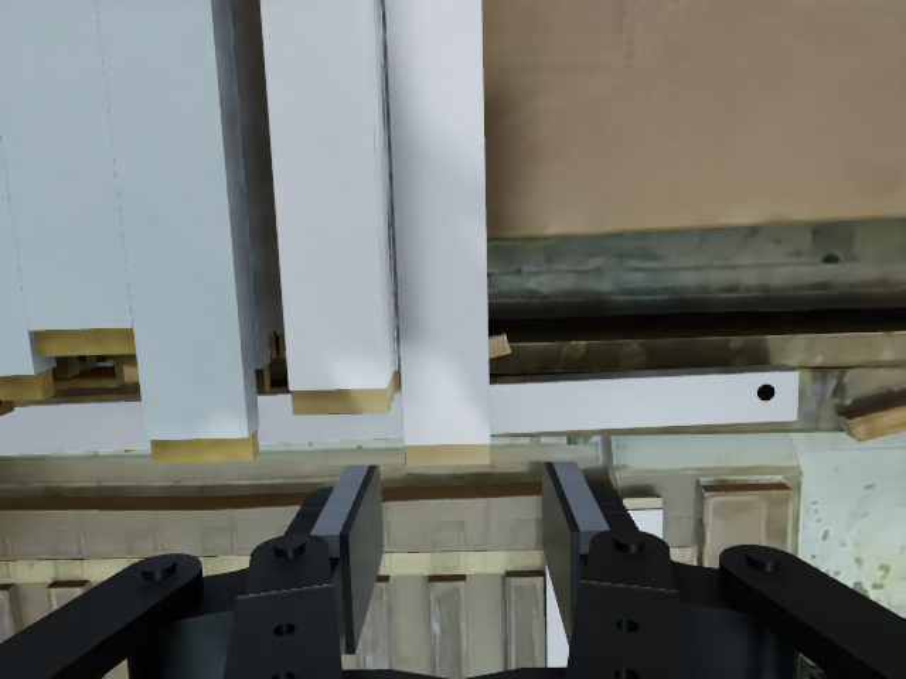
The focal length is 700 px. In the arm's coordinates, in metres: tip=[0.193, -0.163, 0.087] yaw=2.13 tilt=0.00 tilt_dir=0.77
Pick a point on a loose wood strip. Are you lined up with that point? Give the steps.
Loose wood strip: at (865, 423)
Where the gripper would land: (462, 456)
Gap right in the image ≈ 0.186 m
Gap up in the image ≈ -0.038 m, after correcting for the viewing angle (in raw pixels, the point is above the landing spot)
Image right, in the arm's axes = (cos(yaw), sin(yaw)) = (cos(2.13), sin(2.13)) = (-0.531, 0.848)
Image up, in the arm's axes = (-sin(yaw), cos(yaw)) = (-0.848, -0.531)
Move = gap right × image right + gap up × image up = 0.186 × (-0.531, 0.848) + (-0.038) × (-0.848, -0.531) = (-0.067, 0.178) m
Goal = tip + move = (0.193, -0.163) + (-0.067, 0.178) = (0.126, 0.015) m
Length of the move = √((-0.067)² + 0.178²) = 0.190 m
Lined up (within 0.02 m)? 0.190 ≥ 0.02, so no
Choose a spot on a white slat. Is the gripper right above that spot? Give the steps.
White slat: at (428, 54)
Where the gripper would land: (462, 456)
Gap right in the image ≈ -0.006 m
Gap up in the image ≈ 0.100 m
Image right, in the arm's axes = (cos(yaw), sin(yaw)) = (cos(2.13), sin(2.13)) = (-0.531, 0.848)
Image up, in the arm's axes = (-sin(yaw), cos(yaw)) = (-0.848, -0.531)
Move = gap right × image right + gap up × image up = -0.006 × (-0.531, 0.848) + 0.100 × (-0.848, -0.531) = (-0.082, -0.058) m
Goal = tip + move = (0.193, -0.163) + (-0.082, -0.058) = (0.111, -0.221) m
Length of the move = √((-0.082)² + (-0.058)²) = 0.100 m
Lined up (within 0.02 m)? 0.100 ≥ 0.02, so no
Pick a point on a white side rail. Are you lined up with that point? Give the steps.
White side rail: at (711, 386)
Where the gripper would land: (462, 456)
Gap right in the image ≈ 0.109 m
Gap up in the image ≈ -0.015 m, after correcting for the viewing angle (in raw pixels, the point is above the landing spot)
Image right, in the arm's axes = (cos(yaw), sin(yaw)) = (cos(2.13), sin(2.13)) = (-0.531, 0.848)
Image up, in the arm's axes = (-sin(yaw), cos(yaw)) = (-0.848, -0.531)
Move = gap right × image right + gap up × image up = 0.109 × (-0.531, 0.848) + (-0.015) × (-0.848, -0.531) = (-0.045, 0.100) m
Goal = tip + move = (0.193, -0.163) + (-0.045, 0.100) = (0.148, -0.063) m
Length of the move = √((-0.045)² + 0.100²) = 0.110 m
Lined up (within 0.02 m)? 0.110 ≥ 0.02, so no
